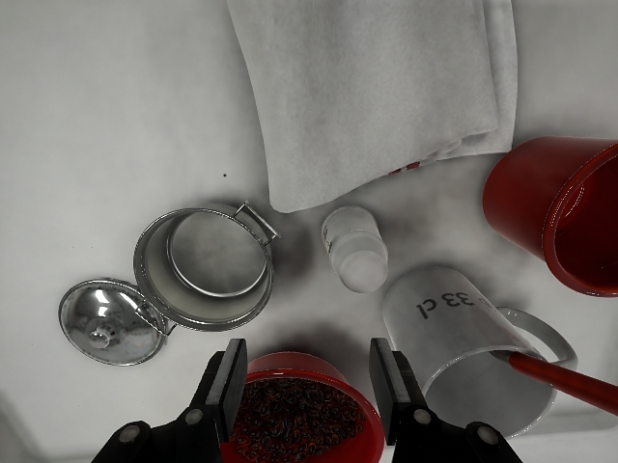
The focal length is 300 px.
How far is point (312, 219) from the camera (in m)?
0.242
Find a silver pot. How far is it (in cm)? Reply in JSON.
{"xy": [193, 266], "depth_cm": 25.3}
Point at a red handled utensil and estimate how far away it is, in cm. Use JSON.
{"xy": [549, 373], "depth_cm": 14.9}
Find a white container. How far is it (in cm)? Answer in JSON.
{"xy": [359, 242], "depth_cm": 18.1}
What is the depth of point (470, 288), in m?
0.224
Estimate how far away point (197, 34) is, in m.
0.198
